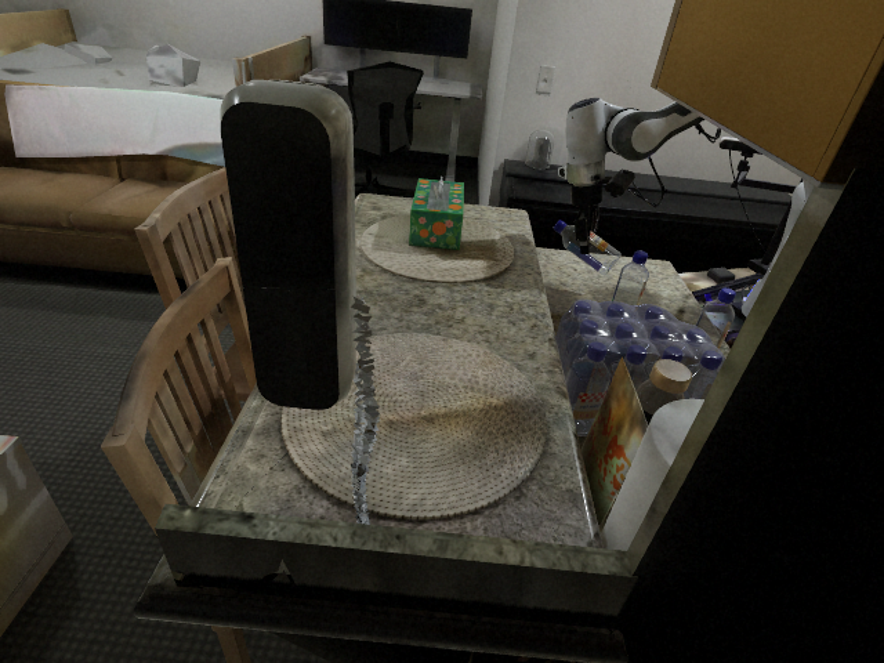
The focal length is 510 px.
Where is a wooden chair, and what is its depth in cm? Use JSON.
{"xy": [163, 404], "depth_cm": 72.8}
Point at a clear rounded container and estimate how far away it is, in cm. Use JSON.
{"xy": [542, 158], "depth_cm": 243.2}
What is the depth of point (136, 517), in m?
1.655
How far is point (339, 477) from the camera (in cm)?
66.0
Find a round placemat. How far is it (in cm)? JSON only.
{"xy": [392, 247], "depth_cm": 121.5}
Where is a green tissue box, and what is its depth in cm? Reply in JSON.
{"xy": [431, 214], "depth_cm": 118.6}
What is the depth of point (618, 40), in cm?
226.4
